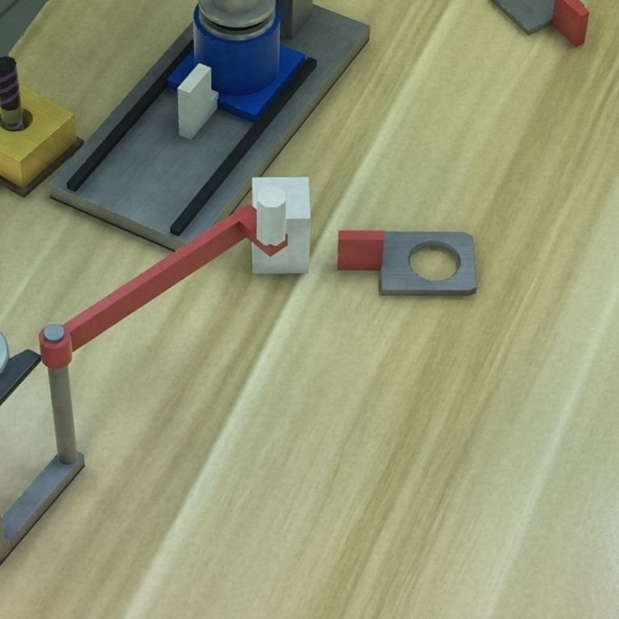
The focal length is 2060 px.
Prompt: Between the dark grey rack @ x=14, y=525 and pixel x=5, y=79, how far is it? Measure in inches.
Response: 11 in

Prompt: Between pixel x=66, y=580 and pixel x=430, y=350, how far is it? Measure in inches.
Response: 9 in

Prompt: Between pixel x=213, y=398 and pixel x=488, y=608, how far is it? Measure in inches.
Response: 7 in

Prompt: Between pixel x=375, y=248 and pixel x=39, y=314, how far is it? Measure in inches.
Response: 7 in

Prompt: camera to the dark grey rack @ x=14, y=525 distance pls
Measure in inches.
Response: 40 in

